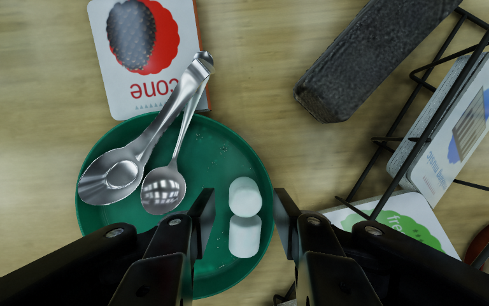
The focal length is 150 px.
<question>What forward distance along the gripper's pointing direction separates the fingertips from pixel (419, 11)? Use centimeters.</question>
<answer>Still 2.4 centimeters.</answer>
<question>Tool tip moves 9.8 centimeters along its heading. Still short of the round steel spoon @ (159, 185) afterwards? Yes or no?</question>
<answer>no</answer>
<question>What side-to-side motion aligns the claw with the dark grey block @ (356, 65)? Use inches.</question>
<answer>Looks like 3.4 inches right.</answer>
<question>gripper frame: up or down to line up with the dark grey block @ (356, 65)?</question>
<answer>Shift up.</answer>
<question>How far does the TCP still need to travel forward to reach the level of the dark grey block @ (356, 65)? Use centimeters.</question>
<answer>It's 2.4 centimeters.</answer>
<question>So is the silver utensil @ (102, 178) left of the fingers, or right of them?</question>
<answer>Should be left.</answer>
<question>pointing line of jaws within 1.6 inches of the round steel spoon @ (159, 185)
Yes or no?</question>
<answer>no</answer>
